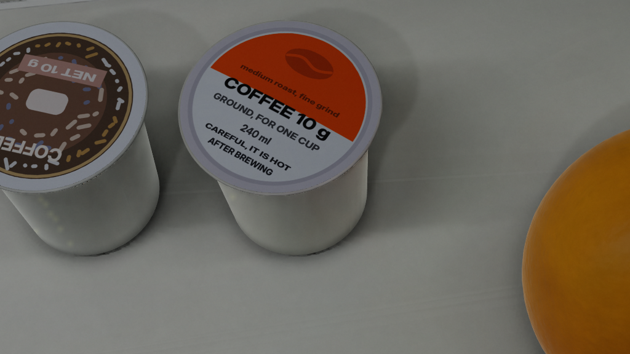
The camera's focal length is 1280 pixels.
Operator: Which is nearer to us in this shot, the spot at pixel [388, 134] or the pod near [259, 91]?
Robot: the pod near [259, 91]
Operator: Depth estimate for the spot at pixel [281, 342], please.
Robot: 327 mm
Operator: I'm wondering how far the spot at pixel [281, 342] is from the pod near [259, 91].
Robot: 66 mm
Operator: Tell me the distance from the viewpoint to the spot at pixel [199, 333].
Robot: 330 mm
Operator: what depth is the spot at pixel [316, 271] at
Robot: 335 mm
